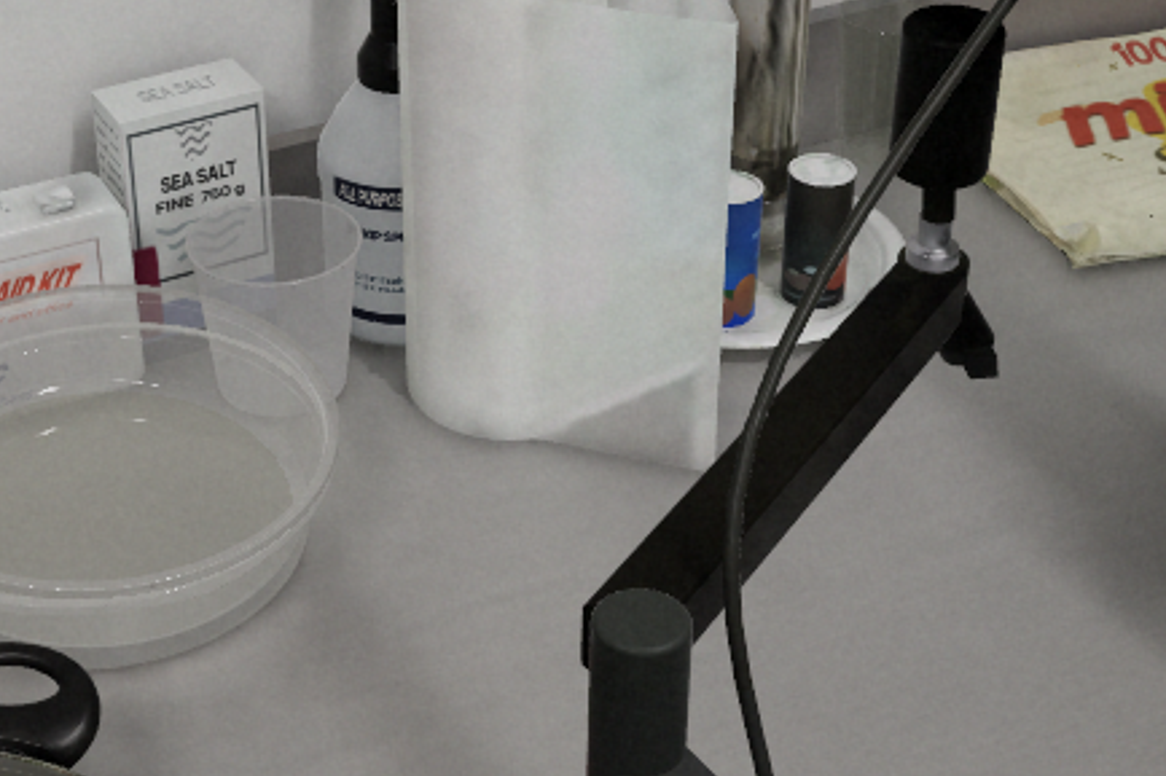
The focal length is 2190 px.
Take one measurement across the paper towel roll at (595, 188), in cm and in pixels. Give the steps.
True size ≈ 18.5 cm
Edge pixels: (403, 178), (727, 195)
Size in pixels = √((727 − 403)² + (195 − 178)²) = 324 px
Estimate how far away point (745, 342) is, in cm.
131.4
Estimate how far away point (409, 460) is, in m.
1.258
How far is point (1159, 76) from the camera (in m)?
1.612
